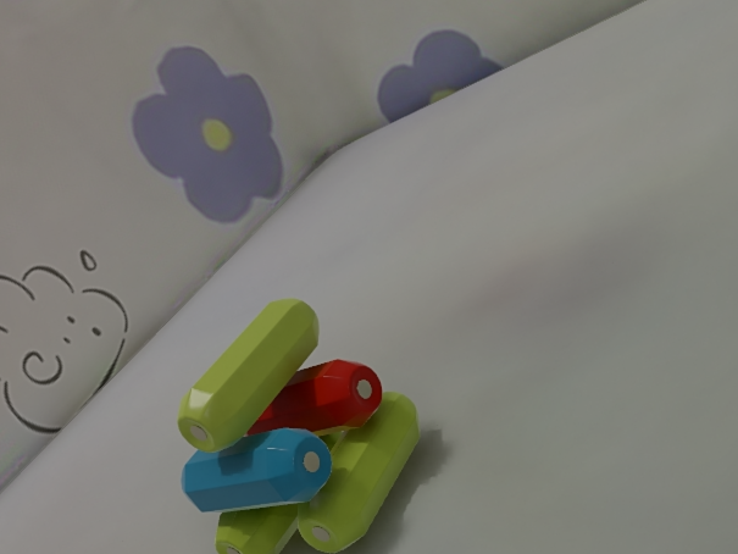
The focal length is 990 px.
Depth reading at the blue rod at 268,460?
Depth: 24.9 cm.
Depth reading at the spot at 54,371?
Depth: 54.1 cm.
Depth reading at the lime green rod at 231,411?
Depth: 25.3 cm.
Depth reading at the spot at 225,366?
Depth: 26.2 cm.
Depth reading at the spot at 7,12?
Depth: 60.4 cm.
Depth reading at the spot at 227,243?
Depth: 66.4 cm.
